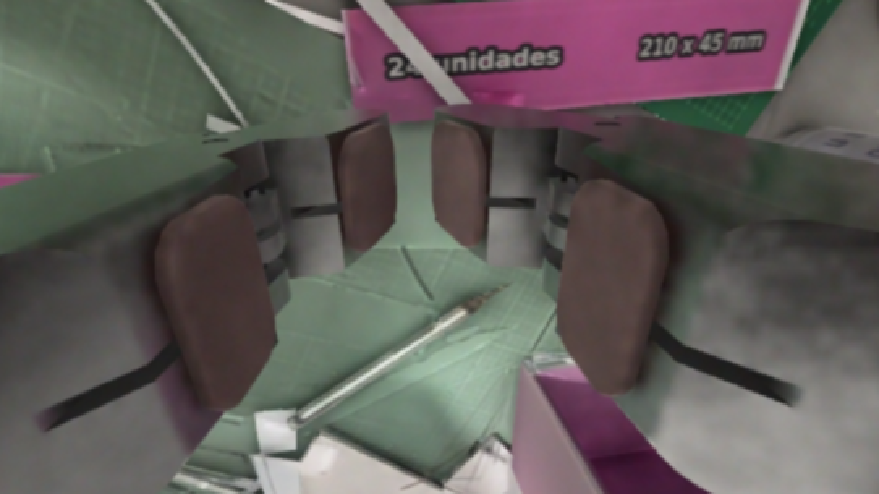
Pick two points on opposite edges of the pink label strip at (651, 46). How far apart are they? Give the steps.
Physical size ≈ 17.2 cm
Edge pixels: (435, 60), (797, 37)
Size in the image = √((797 − 435)² + (60 − 37)²) = 363 px
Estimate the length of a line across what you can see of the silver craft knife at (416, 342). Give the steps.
Physical size ≈ 15.7 cm
Edge pixels: (288, 426), (507, 283)
Size in the image = √((507 − 288)² + (426 − 283)²) = 262 px
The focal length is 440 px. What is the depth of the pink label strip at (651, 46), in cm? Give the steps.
Depth = focal length × physical size / size in the image = 440 × 17.2 / 363 = 20.8 cm
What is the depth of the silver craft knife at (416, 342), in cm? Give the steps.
Depth = focal length × physical size / size in the image = 440 × 15.7 / 262 = 26.4 cm
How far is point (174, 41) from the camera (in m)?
0.178
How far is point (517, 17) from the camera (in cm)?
18.8
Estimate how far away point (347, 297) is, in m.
0.244
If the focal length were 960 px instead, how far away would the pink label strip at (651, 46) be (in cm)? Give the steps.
Depth = focal length × physical size / size in the image = 960 × 17.2 / 363 = 45.5 cm
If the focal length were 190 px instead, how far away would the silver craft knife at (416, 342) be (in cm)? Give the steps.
Depth = focal length × physical size / size in the image = 190 × 15.7 / 262 = 11.4 cm
